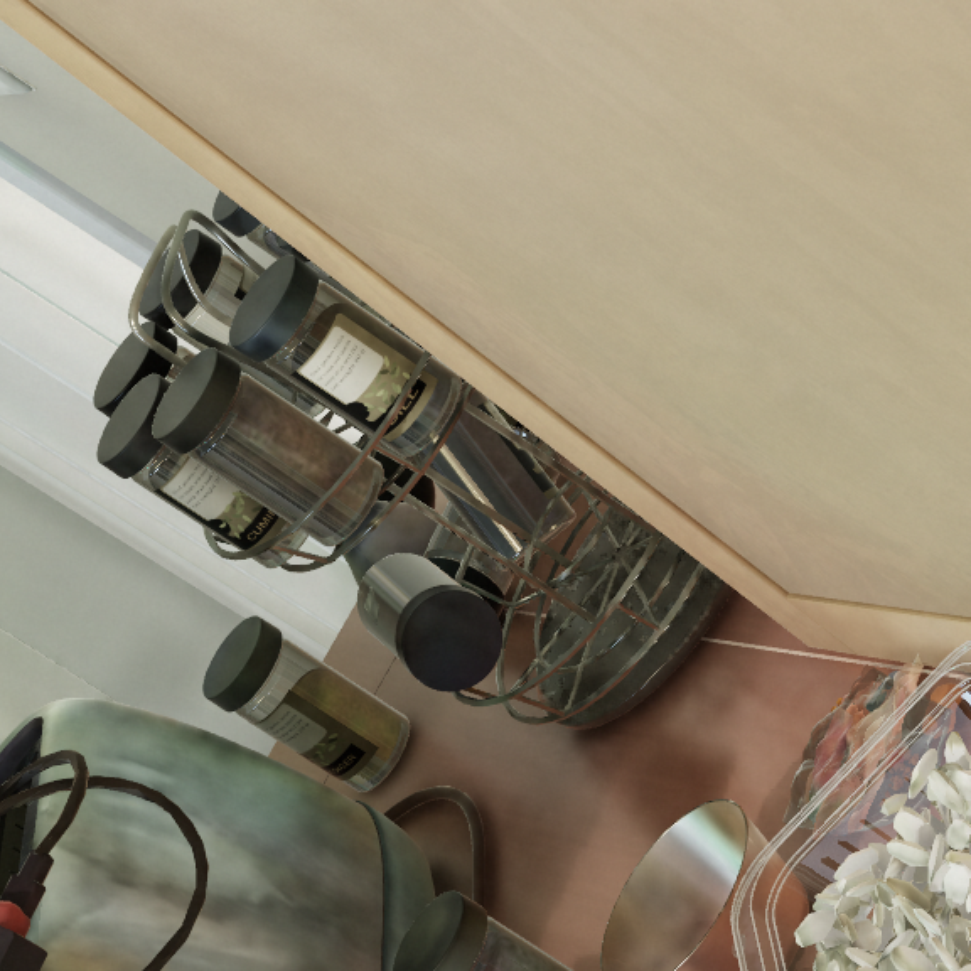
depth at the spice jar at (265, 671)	7.4 ft
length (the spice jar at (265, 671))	0.3 ft
